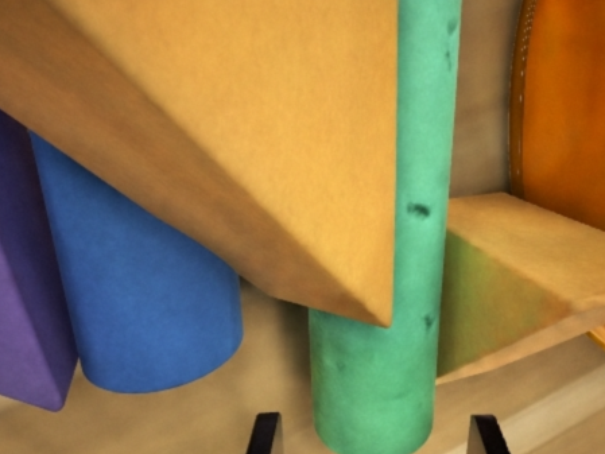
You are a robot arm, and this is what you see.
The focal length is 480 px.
the blue cylinder block near [159, 334] camera range (cm): 11
range to the surface at [383, 305] (cm): 11
shallower of the surface at [251, 408] and the surface at [280, 171]: surface at [280, 171]
